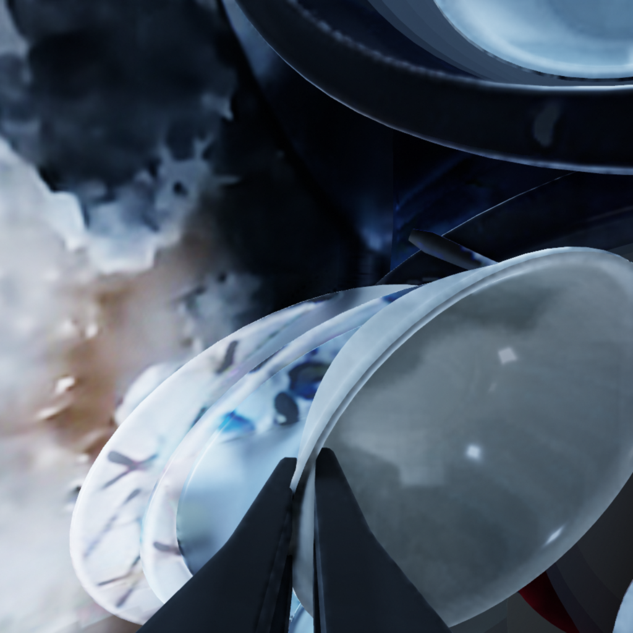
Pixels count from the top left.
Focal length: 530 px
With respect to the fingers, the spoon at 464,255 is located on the right.
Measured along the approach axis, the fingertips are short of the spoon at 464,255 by 116 mm.
